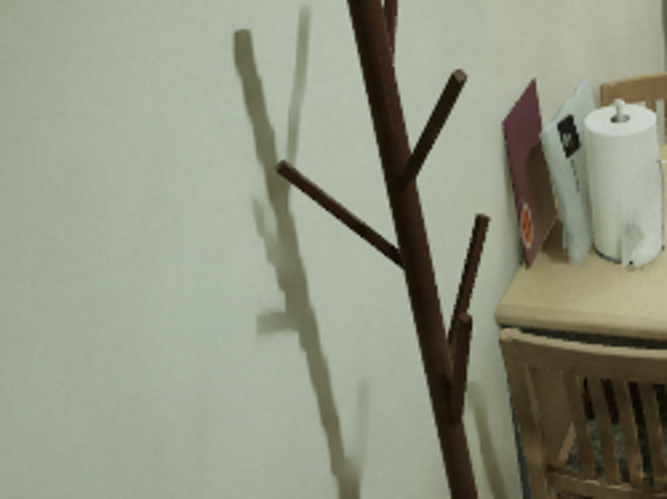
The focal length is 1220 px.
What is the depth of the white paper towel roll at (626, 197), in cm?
249.2
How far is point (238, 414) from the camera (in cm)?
144.3
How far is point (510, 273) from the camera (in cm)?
243.7
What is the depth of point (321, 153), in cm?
161.9
